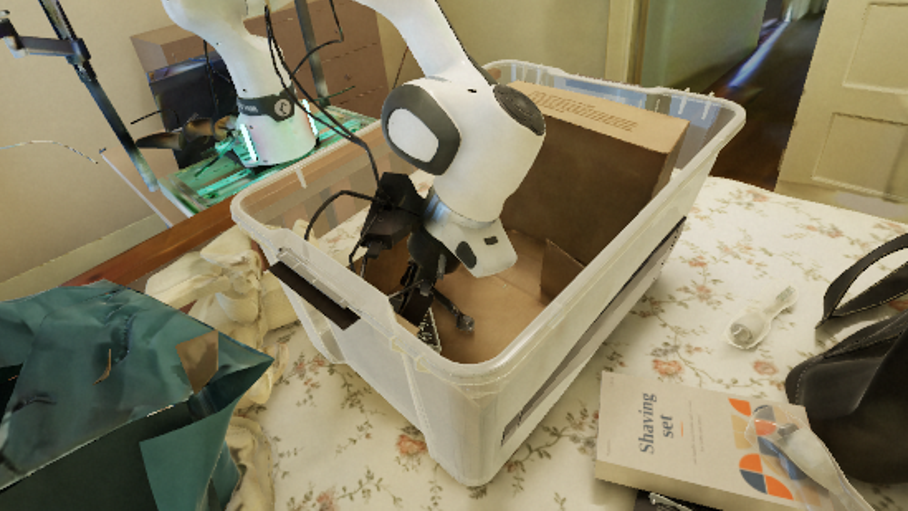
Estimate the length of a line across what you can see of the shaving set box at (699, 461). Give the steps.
Actual size ≈ 11.5 cm
Edges: (692, 502), (712, 390)
Size in pixels = sqrt((712 - 692)^2 + (502 - 390)^2) = 114 px
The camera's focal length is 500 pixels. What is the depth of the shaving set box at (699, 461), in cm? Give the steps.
Depth = focal length * actual size / size in pixels = 500 * 11.5 / 114 = 50.4 cm
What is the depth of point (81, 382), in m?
0.418
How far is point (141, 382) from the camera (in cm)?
40.6
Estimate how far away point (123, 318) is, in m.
0.465
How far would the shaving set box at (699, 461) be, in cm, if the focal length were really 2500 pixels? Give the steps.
Depth = focal length * actual size / size in pixels = 2500 * 11.5 / 114 = 252.2 cm
